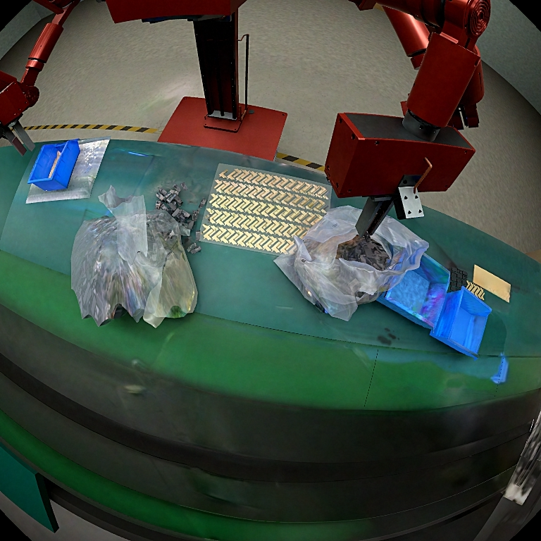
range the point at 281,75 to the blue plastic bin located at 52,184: 1.676 m
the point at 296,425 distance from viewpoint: 0.446 m
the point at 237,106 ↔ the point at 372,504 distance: 1.484 m
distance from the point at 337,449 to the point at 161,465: 0.402 m
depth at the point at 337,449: 0.443 m
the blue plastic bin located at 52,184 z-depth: 0.410 m
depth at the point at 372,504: 0.420 m
